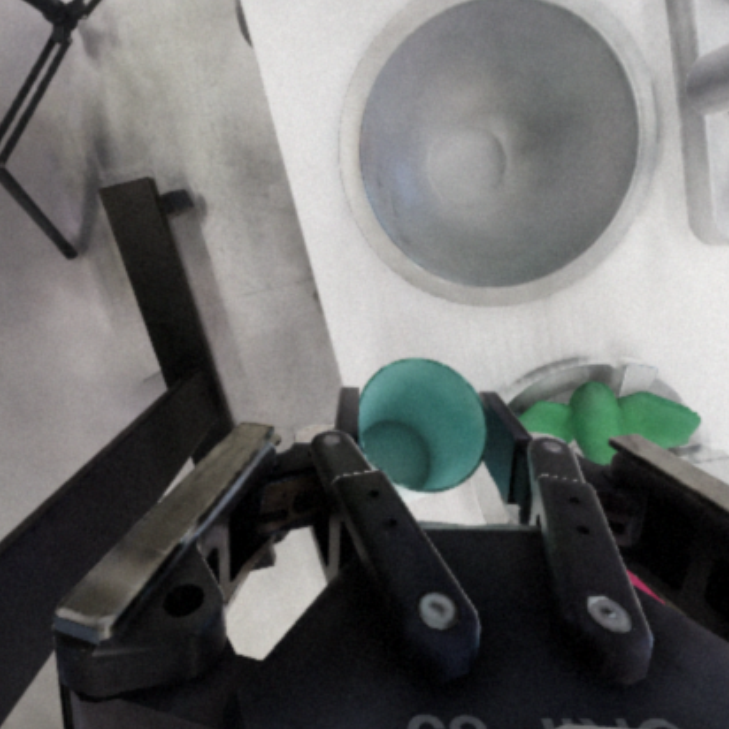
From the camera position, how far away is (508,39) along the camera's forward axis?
0.214 m

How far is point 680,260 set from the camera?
0.231 m

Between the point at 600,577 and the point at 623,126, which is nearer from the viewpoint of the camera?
the point at 600,577

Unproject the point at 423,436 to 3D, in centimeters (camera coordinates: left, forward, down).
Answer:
(-2.9, 21.8, 3.1)

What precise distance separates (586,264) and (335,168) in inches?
5.65

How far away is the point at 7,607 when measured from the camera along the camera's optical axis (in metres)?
0.288

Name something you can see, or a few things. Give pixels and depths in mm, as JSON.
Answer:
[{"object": "gray sink bowl", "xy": [515, 191], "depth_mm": 270}]

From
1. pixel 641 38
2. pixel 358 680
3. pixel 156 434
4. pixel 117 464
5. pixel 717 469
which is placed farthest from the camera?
pixel 156 434

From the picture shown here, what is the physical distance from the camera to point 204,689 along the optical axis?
7.2 cm

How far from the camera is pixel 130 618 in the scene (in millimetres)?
70

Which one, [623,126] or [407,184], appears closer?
[623,126]

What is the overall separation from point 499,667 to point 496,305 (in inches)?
7.44

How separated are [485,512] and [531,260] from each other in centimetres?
14.8

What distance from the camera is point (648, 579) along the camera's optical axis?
0.381 feet

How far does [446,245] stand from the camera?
266 mm

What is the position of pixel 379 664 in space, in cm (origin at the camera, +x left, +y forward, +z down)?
(-0.2, 6.9, 4.1)

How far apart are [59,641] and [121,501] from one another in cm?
38.5

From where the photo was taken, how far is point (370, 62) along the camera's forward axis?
0.191 m
